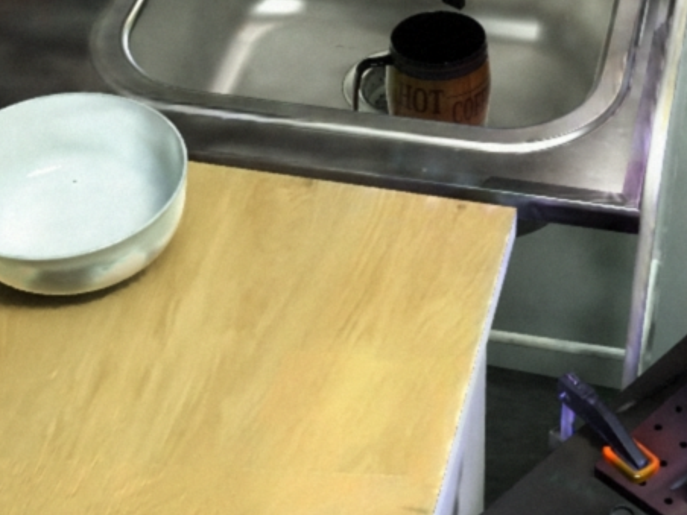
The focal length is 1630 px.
> which is nearer, the white round dish at 44,175 or the brown mug at 455,87
The white round dish is closer to the camera.
> What's the distance to the spot at pixel 139,167 from the camera position?
1.25 meters, roughly.
> What's the range from the camera to the spot at pixel 187,486?
About 1.05 meters from the camera.
